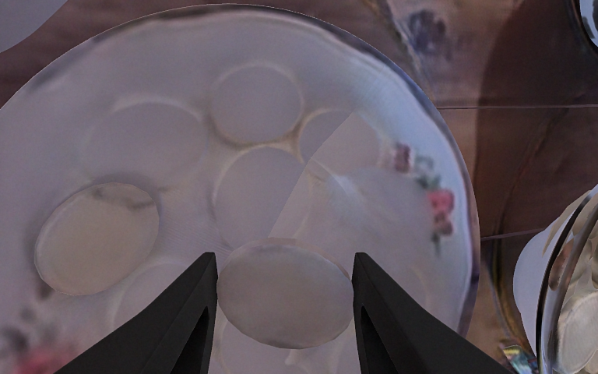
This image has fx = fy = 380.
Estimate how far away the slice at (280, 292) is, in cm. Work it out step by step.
Real size: about 4.0 cm
Edge pixels: (216, 289), (353, 297)
Size in pixels = sqrt((353 - 216)^2 + (297 - 289)^2) = 137 px
Distance from the camera = focal length * real size / size in pixels = 380 * 4.0 / 137 = 11.1 cm
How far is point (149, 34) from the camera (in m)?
0.14
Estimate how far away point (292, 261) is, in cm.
10.5
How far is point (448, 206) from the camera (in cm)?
19.1
